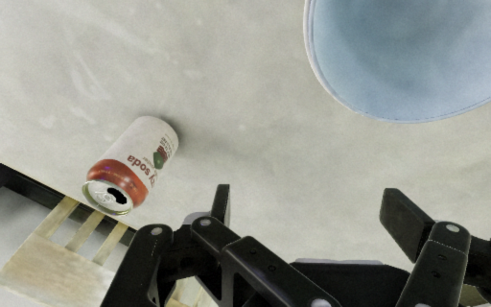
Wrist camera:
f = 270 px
Input: Tell me how long the soda can is, end to end.
Output: About 126 millimeters
Input: What's the actual width across the soda can?
Output: About 64 millimeters
Input: Find the distance between the soda can and the camera.
Output: About 274 millimeters
